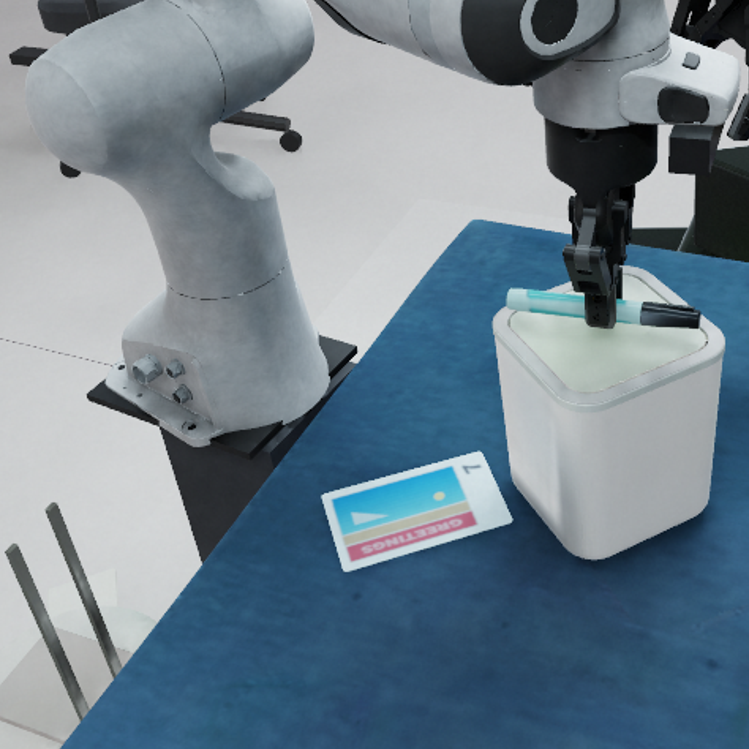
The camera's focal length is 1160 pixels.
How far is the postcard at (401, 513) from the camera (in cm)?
96.2
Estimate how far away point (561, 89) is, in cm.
72.2
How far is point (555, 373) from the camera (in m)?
0.83
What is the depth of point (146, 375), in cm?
106.6
